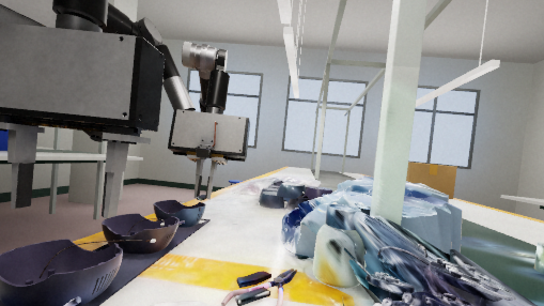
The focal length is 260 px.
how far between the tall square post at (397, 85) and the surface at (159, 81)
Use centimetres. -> 29.0 centimeters
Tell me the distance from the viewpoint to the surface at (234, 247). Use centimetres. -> 44.3 centimeters
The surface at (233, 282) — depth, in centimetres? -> 32.0 centimeters
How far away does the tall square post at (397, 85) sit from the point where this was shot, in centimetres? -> 33.6 centimeters
